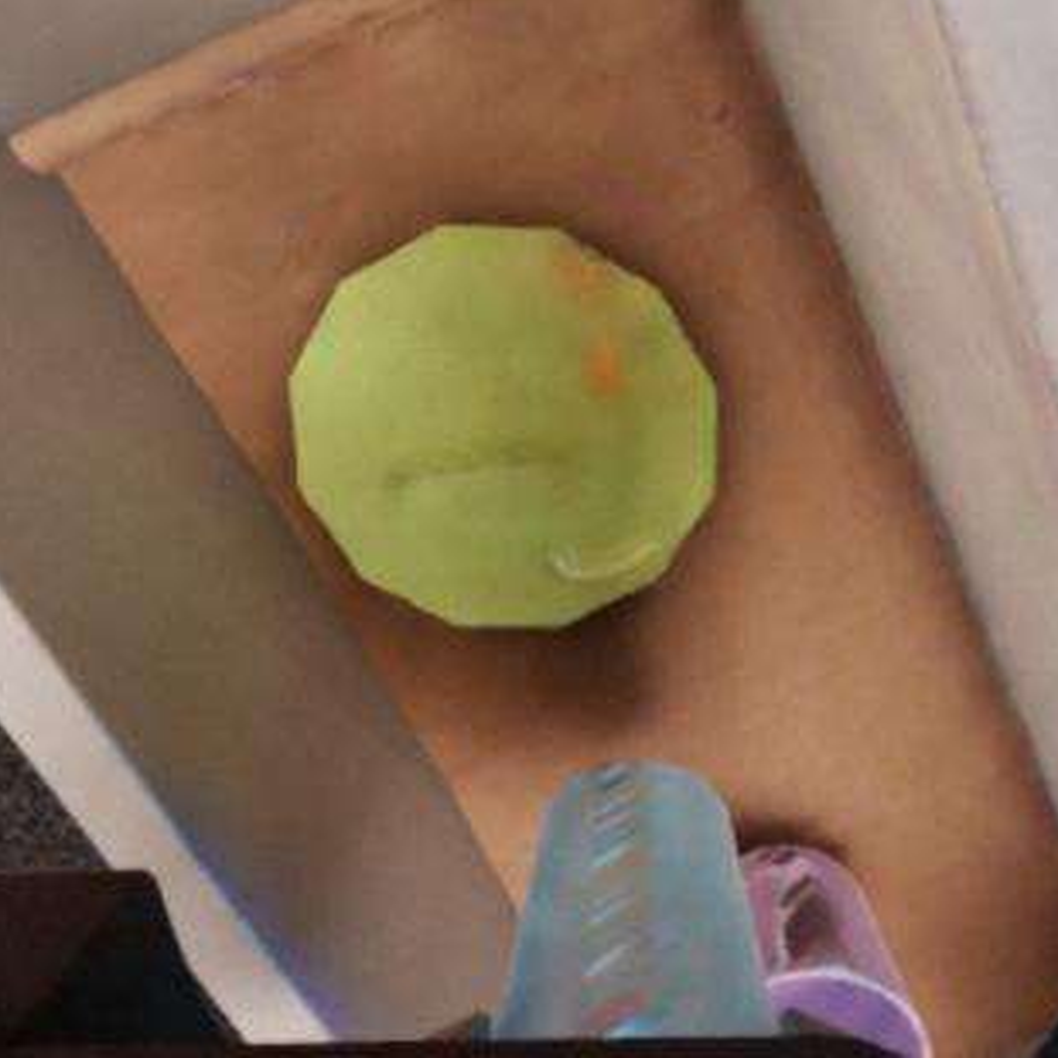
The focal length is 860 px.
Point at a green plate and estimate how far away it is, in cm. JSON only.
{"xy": [544, 414], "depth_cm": 19.9}
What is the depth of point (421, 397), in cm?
19.6
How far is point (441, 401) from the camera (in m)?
0.197
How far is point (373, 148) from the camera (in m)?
0.184
